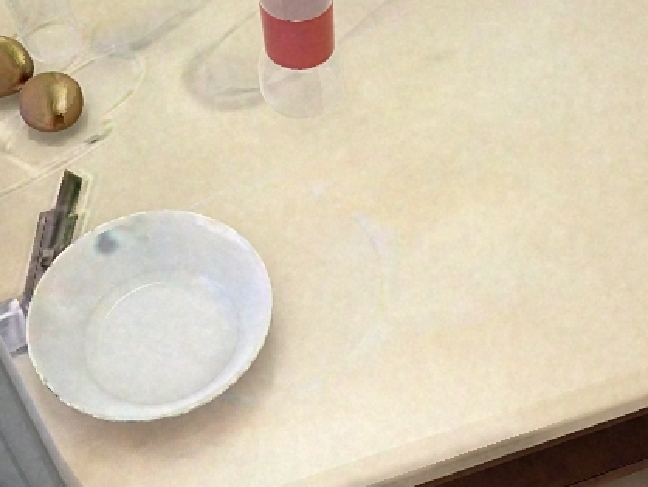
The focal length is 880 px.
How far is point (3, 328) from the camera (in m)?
0.679
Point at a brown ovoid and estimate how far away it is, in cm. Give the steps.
Location: (42, 93)
Endpoints: (51, 71), (51, 131)
Apparent size = 131 - 71 = 60 px
True size ≈ 5.5 cm
Distance from the camera = focal length * true size / apparent size = 880 * 5.5 / 60 = 80.7 cm
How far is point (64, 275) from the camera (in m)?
0.666
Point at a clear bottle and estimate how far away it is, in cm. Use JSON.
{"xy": [303, 31], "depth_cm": 73.3}
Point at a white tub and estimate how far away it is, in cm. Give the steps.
Location: (129, 303)
Endpoints: (27, 315), (272, 315)
Apparent size = 272 - 27 = 245 px
True size ≈ 17.5 cm
Distance from the camera = focal length * true size / apparent size = 880 * 17.5 / 245 = 62.9 cm
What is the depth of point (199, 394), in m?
0.634
